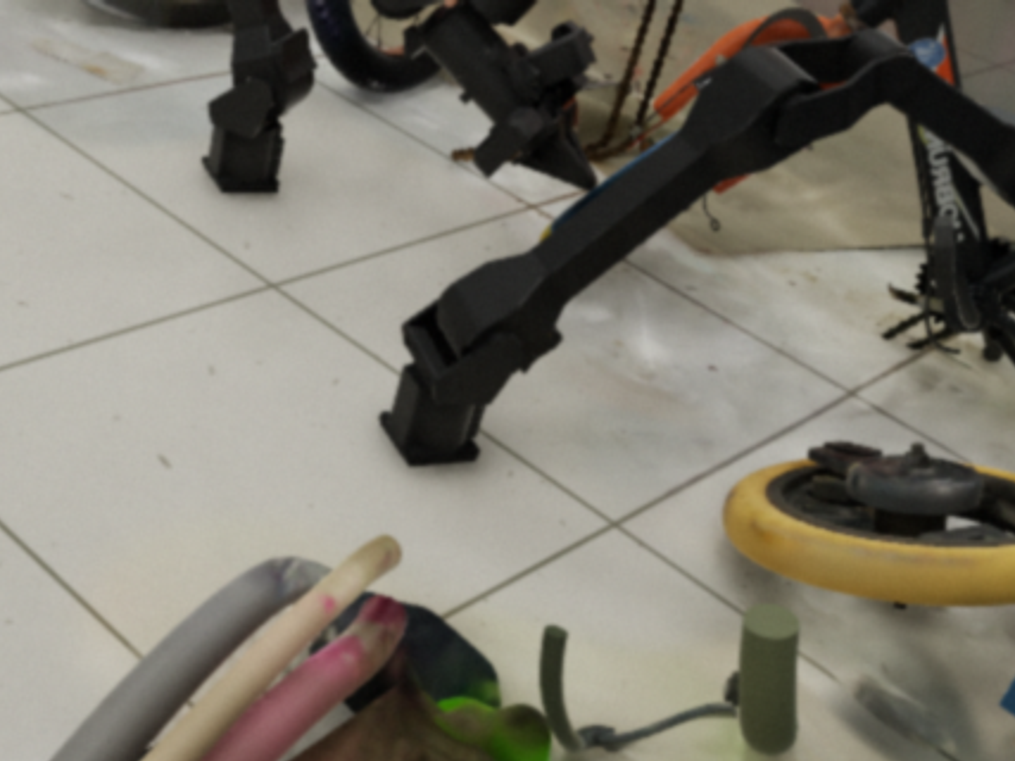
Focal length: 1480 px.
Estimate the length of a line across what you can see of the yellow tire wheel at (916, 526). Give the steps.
Actual span ~ 11.9 cm
Endpoints: (896, 608), (934, 459)
Span in the image = sqrt((934 - 896)**2 + (608 - 459)**2) = 154 px
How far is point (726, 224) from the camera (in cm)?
166.7
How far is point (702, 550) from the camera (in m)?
1.162
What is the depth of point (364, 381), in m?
1.267
